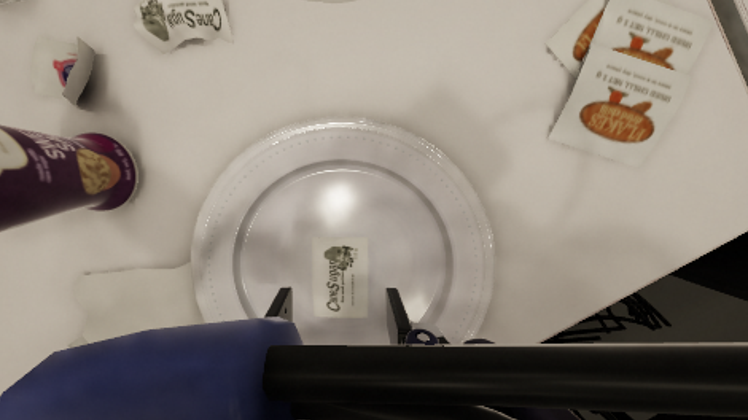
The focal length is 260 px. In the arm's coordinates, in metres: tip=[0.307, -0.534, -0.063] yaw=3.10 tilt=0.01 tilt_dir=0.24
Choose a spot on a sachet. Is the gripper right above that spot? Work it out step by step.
Sachet: at (654, 35)
Where the gripper would land: (341, 282)
Error right in the picture ≈ 0.179 m
Error up in the picture ≈ 0.151 m
Picture right, in the arm's axes = (cos(yaw), sin(yaw)) = (cos(3.10), sin(3.10)) = (-0.999, 0.042)
Picture up, in the arm's axes = (-sin(yaw), cos(yaw)) = (-0.042, -0.999)
Move = error right × picture right + error up × picture up = 0.179 × (-0.999, 0.042) + 0.151 × (-0.042, -0.999) = (-0.185, -0.143) m
New position = tip + move = (0.307, -0.534) + (-0.185, -0.143) = (0.122, -0.677) m
Length of the move = √((-0.185)² + (-0.143)²) = 0.234 m
Lined up (within 0.02 m)? 0.234 ≥ 0.02, so no
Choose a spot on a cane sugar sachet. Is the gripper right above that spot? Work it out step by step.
Cane sugar sachet: at (349, 287)
Where the gripper would land: (341, 282)
Error right in the picture ≈ 0.005 m
Error up in the picture ≈ -0.003 m
Picture right, in the arm's axes = (cos(yaw), sin(yaw)) = (cos(3.10), sin(3.10)) = (-0.999, 0.042)
Picture up, in the arm's axes = (-sin(yaw), cos(yaw)) = (-0.042, -0.999)
Move = error right × picture right + error up × picture up = 0.005 × (-0.999, 0.042) + (-0.003) × (-0.042, -0.999) = (-0.005, 0.003) m
New position = tip + move = (0.307, -0.534) + (-0.005, 0.003) = (0.302, -0.531) m
Length of the move = √((-0.005)² + 0.003²) = 0.006 m
Lined up (within 0.02 m)? 0.006 < 0.02, so yes
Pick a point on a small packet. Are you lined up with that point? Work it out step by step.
Small packet: at (627, 124)
Where the gripper would land: (341, 282)
Error right in the picture ≈ 0.170 m
Error up in the picture ≈ 0.101 m
Picture right, in the arm's axes = (cos(yaw), sin(yaw)) = (cos(3.10), sin(3.10)) = (-0.999, 0.042)
Picture up, in the arm's axes = (-sin(yaw), cos(yaw)) = (-0.042, -0.999)
Move = error right × picture right + error up × picture up = 0.170 × (-0.999, 0.042) + 0.101 × (-0.042, -0.999) = (-0.174, -0.094) m
New position = tip + move = (0.307, -0.534) + (-0.174, -0.094) = (0.133, -0.628) m
Length of the move = √((-0.174)² + (-0.094)²) = 0.198 m
Lined up (within 0.02 m)? 0.198 ≥ 0.02, so no
